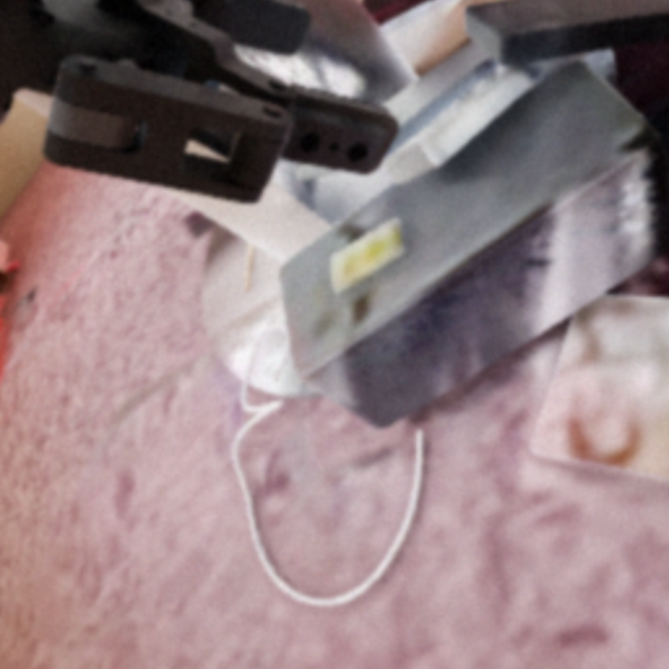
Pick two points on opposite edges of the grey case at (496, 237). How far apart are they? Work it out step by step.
Physical span ≈ 19.3 cm
Endpoints: (296, 372), (655, 132)
Span in the image = √((655 − 296)² + (372 − 132)²) = 432 px
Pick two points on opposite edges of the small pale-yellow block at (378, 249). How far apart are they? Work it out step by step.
Physical span ≈ 4.2 cm
Endpoints: (332, 278), (405, 233)
Span in the image = √((405 − 332)² + (278 − 233)²) = 86 px
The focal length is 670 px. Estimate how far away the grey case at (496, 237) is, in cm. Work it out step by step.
Distance from the camera = focal length × physical span ÷ span in the image = 670 × 19.3 ÷ 432 = 29.9 cm
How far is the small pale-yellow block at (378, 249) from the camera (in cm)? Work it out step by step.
Distance from the camera = focal length × physical span ÷ span in the image = 670 × 4.2 ÷ 86 = 32.7 cm
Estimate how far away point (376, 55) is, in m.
0.40
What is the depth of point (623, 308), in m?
0.31
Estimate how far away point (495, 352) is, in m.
0.33
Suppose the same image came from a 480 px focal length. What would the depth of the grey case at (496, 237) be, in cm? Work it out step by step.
Distance from the camera = focal length × physical span ÷ span in the image = 480 × 19.3 ÷ 432 = 21.4 cm
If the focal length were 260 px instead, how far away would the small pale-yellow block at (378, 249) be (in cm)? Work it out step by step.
Distance from the camera = focal length × physical span ÷ span in the image = 260 × 4.2 ÷ 86 = 12.7 cm
